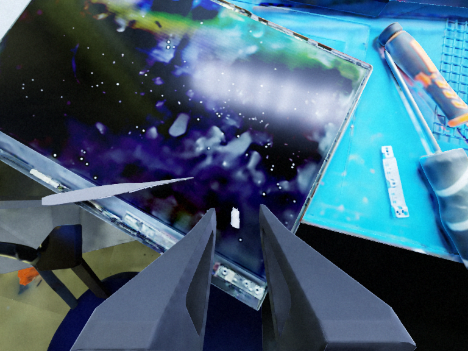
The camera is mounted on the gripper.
In the wrist cam view, is the surface at <354, 63> up or down from where the gripper points, and by how much? Roughly is fine. Don't use digits. Answer: nine centimetres up
For alignment with the white bracket located at <394, 188>, would you move the gripper left or right? Answer: right
Measured only along the gripper's pointing direction, how far away from the fingertips is the white bracket located at <394, 188>? Roughly is fine. Don't use digits. Answer: two centimetres
The surface at <170, 61> — how far ahead of the fingertips along the approach axis? Roughly is fine. Don't use digits. Answer: nine centimetres
Is the target, the surface at <170, 61>, left or right of where the fingers are? Answer: left
fingertips to the surface at <354, 63>, forward component along the gripper's pointing direction only? Roughly is fine. Don't use digits. Answer: nine centimetres
From the fingertips, how far forward (along the gripper axis) is the surface at <197, 120>? Roughly is fine. Don't use digits. Answer: five centimetres
how to center the jaws on the surface at <197, 120>? left or right, up or down, how much
Roughly is fine. Don't use digits. Answer: three centimetres left / five centimetres up
